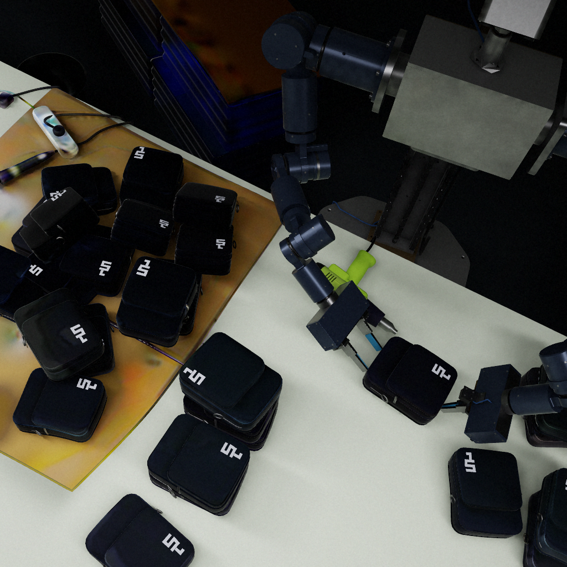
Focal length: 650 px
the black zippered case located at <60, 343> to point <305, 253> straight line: 0.54 m
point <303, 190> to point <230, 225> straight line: 1.21 m
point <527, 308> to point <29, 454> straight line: 1.96 m
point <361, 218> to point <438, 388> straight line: 0.91 m
